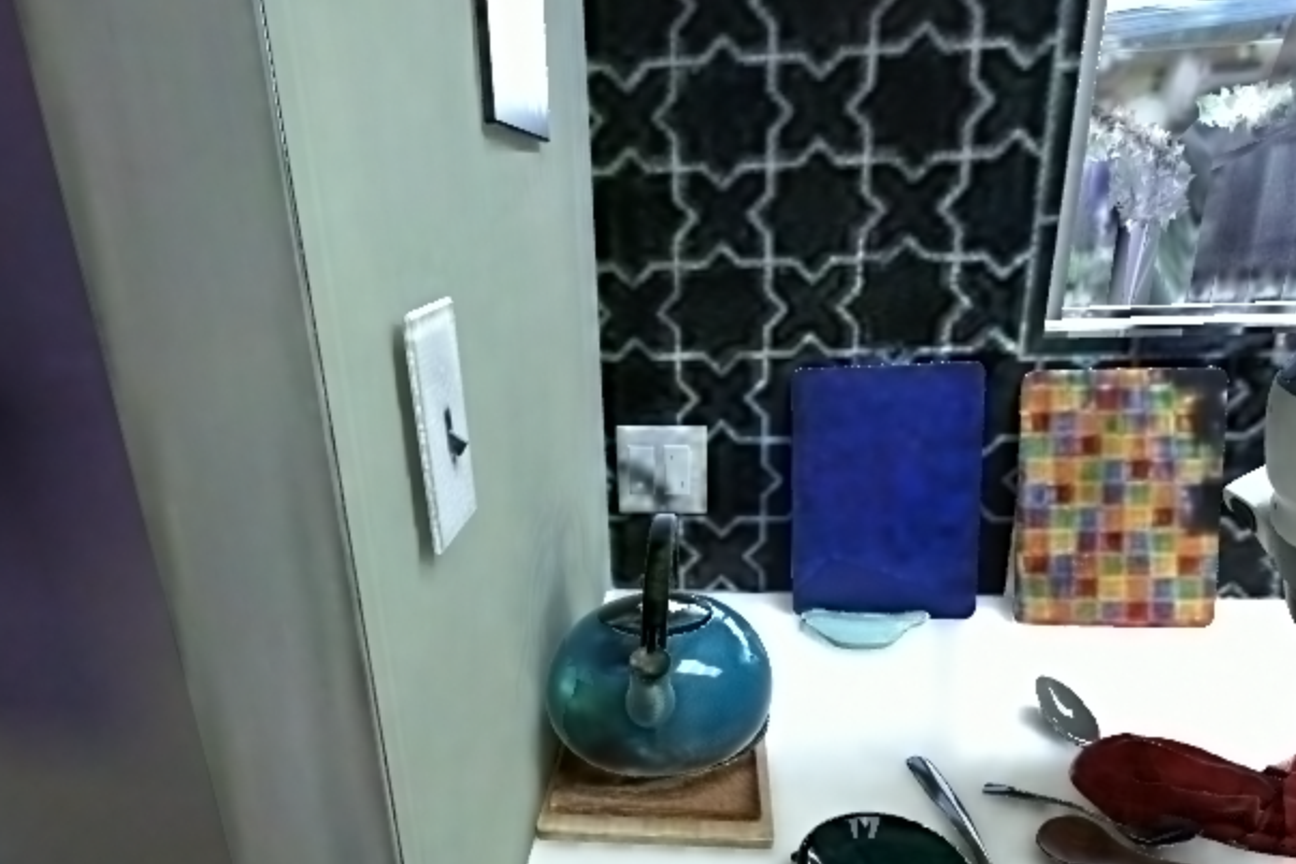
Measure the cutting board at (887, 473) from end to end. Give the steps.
Actual size ≈ 31.0 cm
Opposite edges: (887, 365), (887, 614)
Size in pixels = 614 - 365 = 249 px
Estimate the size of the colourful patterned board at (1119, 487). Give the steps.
Actual size ≈ 30.8 cm
Opposite edges: (1115, 627), (1124, 369)
Size in pixels = √((1124 - 1115)² + (627 - 369)²) = 258 px
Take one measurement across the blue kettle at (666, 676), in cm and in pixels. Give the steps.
Actual size ≈ 18.4 cm
Opposite edges: (597, 766), (722, 604)
Size in pixels = √((722 - 597)² + (766 - 604)²) = 205 px
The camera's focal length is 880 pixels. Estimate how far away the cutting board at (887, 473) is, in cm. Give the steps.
Depth = focal length × actual size / size in pixels = 880 × 31.0 / 249 = 109.6 cm
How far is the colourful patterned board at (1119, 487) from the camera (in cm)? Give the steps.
Depth = focal length × actual size / size in pixels = 880 × 30.8 / 258 = 105.1 cm
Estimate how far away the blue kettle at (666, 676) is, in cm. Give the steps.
Depth = focal length × actual size / size in pixels = 880 × 18.4 / 205 = 79.0 cm
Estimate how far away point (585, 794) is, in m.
0.781
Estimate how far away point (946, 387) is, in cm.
107.1
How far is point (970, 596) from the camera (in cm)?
110.8
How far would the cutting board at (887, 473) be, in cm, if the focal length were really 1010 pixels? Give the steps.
Depth = focal length × actual size / size in pixels = 1010 × 31.0 / 249 = 125.7 cm
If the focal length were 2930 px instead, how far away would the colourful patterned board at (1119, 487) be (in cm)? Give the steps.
Depth = focal length × actual size / size in pixels = 2930 × 30.8 / 258 = 349.8 cm
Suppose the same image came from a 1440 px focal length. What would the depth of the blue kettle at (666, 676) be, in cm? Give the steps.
Depth = focal length × actual size / size in pixels = 1440 × 18.4 / 205 = 129.2 cm
